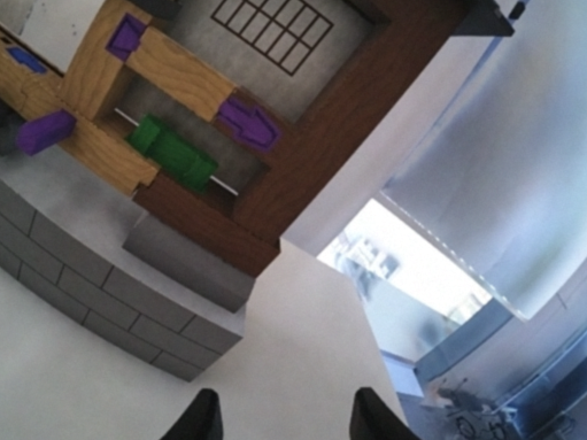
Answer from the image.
alignment move for the wooden beam @ [102, 159]? 10.3 cm to the left, 7.8 cm up
Depth estimate for the peg, please. 14.6 cm
Before grasping, in my camera's picture, do I need to go up or down to point straight at the peg? up
